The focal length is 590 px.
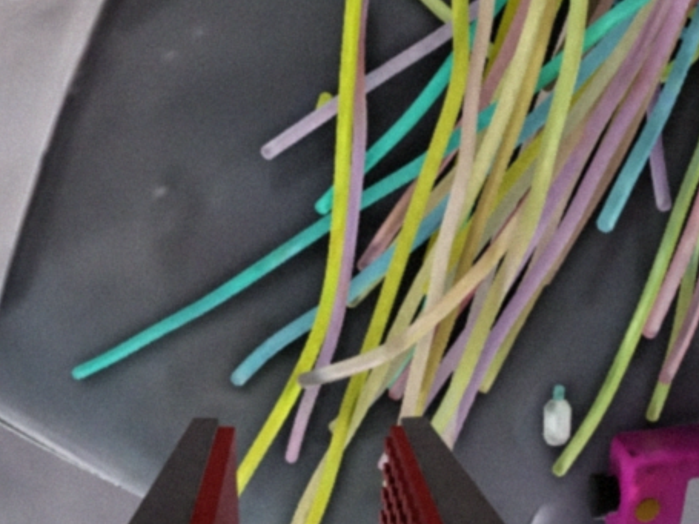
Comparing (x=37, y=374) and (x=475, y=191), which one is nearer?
(x=475, y=191)

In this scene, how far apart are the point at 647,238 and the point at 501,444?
11.7cm

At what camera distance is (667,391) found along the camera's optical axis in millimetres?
247

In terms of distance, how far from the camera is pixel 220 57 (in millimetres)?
259

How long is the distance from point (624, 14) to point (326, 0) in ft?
0.43

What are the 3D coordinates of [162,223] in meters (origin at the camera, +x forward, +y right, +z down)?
(0.270, -0.089, -0.018)

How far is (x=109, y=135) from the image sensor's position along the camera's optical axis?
0.882 ft

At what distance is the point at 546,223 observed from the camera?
23.5 cm

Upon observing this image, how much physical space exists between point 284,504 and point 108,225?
0.544 ft

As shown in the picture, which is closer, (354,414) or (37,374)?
(354,414)

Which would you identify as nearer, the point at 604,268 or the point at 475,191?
the point at 475,191

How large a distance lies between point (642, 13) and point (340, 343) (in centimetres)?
19.6

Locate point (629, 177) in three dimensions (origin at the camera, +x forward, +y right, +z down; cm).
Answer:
(21.4, 11.1, -3.2)

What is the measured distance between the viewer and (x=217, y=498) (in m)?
0.07

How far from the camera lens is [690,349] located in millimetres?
250

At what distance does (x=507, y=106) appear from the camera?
0.22 metres

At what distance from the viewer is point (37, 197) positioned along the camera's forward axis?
276mm

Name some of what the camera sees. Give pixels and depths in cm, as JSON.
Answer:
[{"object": "chenille stem", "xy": [524, 232], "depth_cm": 22.7}]
